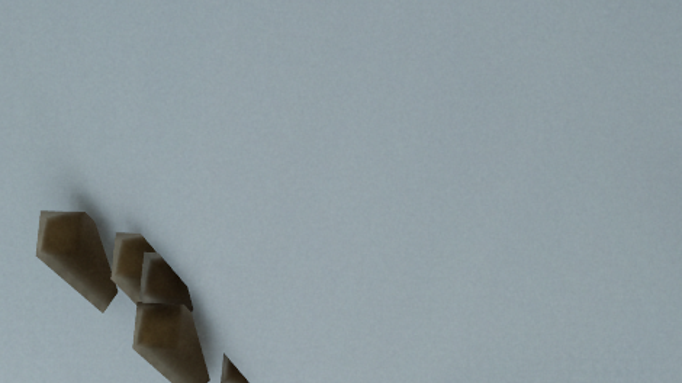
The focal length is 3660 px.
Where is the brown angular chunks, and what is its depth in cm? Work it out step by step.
Position in the image: (158, 298)
Endpoints: (52, 210), (203, 354)
Size in pixels = sqrt((203 - 52)^2 + (354 - 210)^2) = 209 px
Real size: about 1.3 cm
Depth = focal length * real size / size in pixels = 3660 * 1.3 / 209 = 22.8 cm
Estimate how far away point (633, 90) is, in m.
0.143
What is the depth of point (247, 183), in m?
0.192
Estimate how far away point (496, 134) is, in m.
0.157
